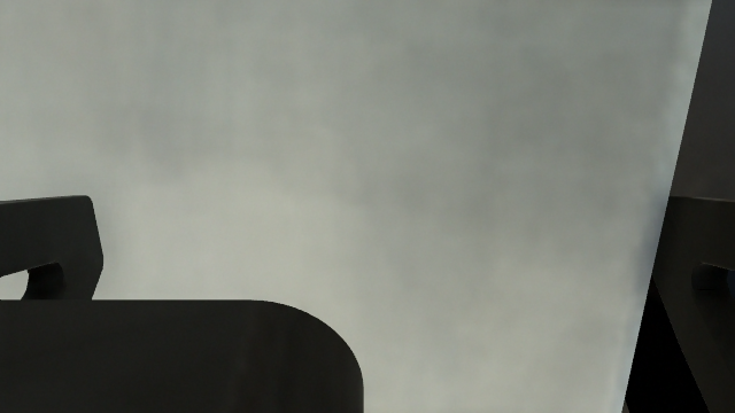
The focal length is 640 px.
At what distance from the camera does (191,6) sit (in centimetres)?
11.1

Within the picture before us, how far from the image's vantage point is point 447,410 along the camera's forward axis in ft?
0.447

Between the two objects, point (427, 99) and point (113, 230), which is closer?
point (427, 99)

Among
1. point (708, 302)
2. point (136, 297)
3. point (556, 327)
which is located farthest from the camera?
point (136, 297)

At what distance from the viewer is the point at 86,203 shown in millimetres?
110

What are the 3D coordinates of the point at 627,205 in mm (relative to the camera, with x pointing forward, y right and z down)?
(108, 44, 0)

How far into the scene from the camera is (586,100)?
0.103 meters

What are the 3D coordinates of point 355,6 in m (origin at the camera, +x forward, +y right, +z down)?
(0.105, -0.002, -0.033)

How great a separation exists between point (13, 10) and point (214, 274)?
63 mm

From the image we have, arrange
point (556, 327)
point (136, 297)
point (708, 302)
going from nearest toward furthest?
point (708, 302) → point (556, 327) → point (136, 297)

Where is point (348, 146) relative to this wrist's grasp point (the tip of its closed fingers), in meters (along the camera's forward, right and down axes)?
(0.000, -0.005, -0.015)

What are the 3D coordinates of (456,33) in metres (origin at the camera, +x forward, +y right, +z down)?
(0.103, 0.014, -0.028)

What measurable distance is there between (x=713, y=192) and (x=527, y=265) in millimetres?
663

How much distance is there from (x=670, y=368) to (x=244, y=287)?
0.606m

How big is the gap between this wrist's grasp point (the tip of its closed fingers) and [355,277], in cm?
1.6

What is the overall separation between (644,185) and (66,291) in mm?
96

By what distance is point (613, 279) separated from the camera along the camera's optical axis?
0.115m

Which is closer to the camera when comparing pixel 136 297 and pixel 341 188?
pixel 341 188

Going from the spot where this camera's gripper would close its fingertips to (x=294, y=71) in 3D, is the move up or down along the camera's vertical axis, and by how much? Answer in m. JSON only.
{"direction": "up", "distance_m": 0.028}

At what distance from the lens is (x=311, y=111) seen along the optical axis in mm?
114

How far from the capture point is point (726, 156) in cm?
66.7

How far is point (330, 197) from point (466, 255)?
0.028 meters

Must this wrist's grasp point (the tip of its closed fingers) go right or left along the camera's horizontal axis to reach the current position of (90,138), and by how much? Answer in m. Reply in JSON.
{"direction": "left", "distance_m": 0.057}

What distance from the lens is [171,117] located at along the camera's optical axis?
0.121m

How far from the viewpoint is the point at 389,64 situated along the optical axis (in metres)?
0.107

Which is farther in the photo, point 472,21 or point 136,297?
point 136,297

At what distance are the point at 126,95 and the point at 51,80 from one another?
0.053 ft
